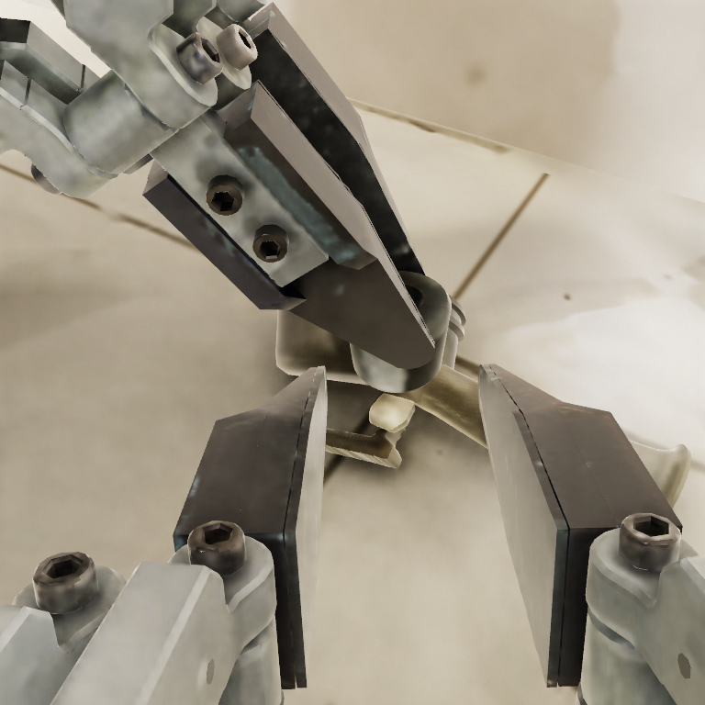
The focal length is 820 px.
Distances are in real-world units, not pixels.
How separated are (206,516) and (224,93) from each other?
0.181ft

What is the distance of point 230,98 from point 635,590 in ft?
0.255

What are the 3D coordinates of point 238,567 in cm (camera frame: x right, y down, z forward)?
(-1.0, 2.0, 7.4)

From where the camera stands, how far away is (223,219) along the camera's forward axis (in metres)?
0.118

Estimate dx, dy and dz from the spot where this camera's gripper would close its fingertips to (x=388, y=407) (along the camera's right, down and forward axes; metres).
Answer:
(0.002, 0.012, 0.107)

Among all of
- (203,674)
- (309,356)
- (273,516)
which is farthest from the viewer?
(309,356)

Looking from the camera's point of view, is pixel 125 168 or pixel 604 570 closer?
pixel 604 570

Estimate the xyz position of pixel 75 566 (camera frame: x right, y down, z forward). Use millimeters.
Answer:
(-24, 19, 72)

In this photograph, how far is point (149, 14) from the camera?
3.43 inches

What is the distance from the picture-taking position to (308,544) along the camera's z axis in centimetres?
9.7

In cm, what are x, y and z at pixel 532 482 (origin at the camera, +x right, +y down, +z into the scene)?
(2.1, 1.5, 9.4)

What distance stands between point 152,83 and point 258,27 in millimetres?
48

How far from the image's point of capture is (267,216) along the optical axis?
4.64 inches

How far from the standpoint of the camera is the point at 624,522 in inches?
2.93

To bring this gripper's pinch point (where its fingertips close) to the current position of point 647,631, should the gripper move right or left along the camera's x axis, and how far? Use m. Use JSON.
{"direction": "right", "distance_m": 0.016}

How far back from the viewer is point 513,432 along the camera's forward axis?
10.6 centimetres

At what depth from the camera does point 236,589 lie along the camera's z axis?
0.072 m

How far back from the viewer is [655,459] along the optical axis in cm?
24.5

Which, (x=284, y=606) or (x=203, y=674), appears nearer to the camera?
(x=203, y=674)

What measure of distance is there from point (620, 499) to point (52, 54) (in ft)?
0.285

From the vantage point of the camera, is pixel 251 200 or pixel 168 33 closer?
pixel 168 33

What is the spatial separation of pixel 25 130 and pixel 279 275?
0.139 feet

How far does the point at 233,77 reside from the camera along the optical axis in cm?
10.5

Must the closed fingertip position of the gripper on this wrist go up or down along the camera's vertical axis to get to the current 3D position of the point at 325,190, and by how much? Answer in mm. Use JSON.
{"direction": "up", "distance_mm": 28}

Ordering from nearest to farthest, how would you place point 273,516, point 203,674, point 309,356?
point 203,674
point 273,516
point 309,356

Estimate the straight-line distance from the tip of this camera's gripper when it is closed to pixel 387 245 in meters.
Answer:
0.031
